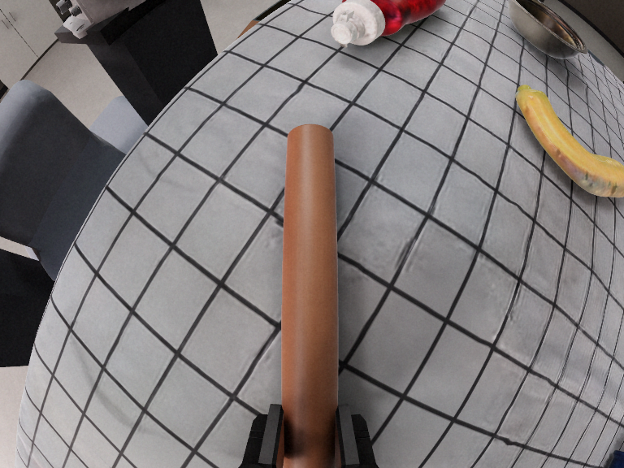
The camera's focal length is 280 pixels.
Given the metal bowl at pixel (556, 41) and the yellow banana at pixel (611, 173), the farther one from the lens is the metal bowl.
Given point (299, 87) and the reddish-brown rod at pixel (314, 292), the farther one from the lens is point (299, 87).
Given point (530, 437) and point (579, 309), the farther one from the lens is point (579, 309).
Point (302, 129) has a depth from the camera of 13.5 cm.
